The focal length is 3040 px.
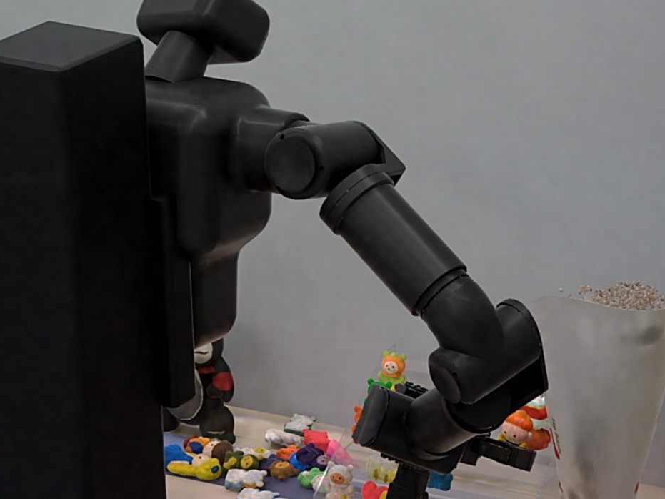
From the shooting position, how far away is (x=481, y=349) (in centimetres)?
348.7

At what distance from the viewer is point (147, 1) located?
147.54 inches

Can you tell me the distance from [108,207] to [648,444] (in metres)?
0.798

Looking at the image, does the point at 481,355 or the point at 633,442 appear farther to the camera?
the point at 633,442

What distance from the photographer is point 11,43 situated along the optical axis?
3.494 meters

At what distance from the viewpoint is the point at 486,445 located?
391.1 cm

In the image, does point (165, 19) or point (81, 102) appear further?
point (165, 19)

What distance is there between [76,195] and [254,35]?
0.376 meters

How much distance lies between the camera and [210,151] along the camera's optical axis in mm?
3574

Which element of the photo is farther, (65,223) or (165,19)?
(165,19)

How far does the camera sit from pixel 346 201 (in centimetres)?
352.7

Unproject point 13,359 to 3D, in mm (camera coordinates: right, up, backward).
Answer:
(-375, -129, -3568)

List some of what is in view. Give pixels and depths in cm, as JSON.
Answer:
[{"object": "dried flower bouquet", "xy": [608, 362], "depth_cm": 374.7}, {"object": "yellow haired figurine", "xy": [190, 461], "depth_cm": 424.5}, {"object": "white bear", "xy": [340, 485], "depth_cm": 411.0}]

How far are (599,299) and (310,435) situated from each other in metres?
0.677

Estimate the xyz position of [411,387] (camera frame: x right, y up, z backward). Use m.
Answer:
(0.099, -0.174, -3.829)

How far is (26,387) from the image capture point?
357.0 cm

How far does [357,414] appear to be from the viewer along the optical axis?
13.654 ft

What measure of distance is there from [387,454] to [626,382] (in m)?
0.308
